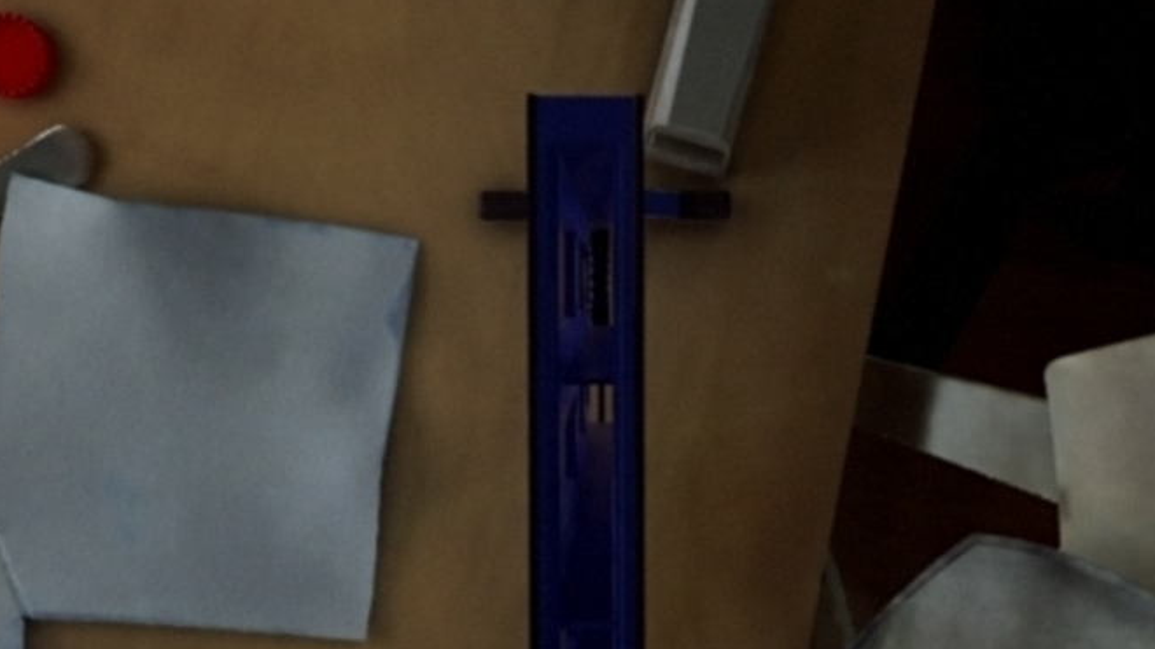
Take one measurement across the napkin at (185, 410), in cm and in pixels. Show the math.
Actual span ≈ 16.5 cm
Edges: (151, 624), (218, 210)
Span in the image = √((218 − 151)² + (624 − 210)²) = 419 px
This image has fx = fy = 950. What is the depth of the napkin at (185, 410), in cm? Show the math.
Distance = focal length × actual span ÷ span in the image = 950 × 16.5 ÷ 419 = 37.4 cm
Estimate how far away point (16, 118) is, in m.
0.375
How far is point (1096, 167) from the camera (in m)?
0.818
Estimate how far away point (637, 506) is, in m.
0.137
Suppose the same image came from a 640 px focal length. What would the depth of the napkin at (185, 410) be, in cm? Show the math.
Distance = focal length × actual span ÷ span in the image = 640 × 16.5 ÷ 419 = 25.2 cm
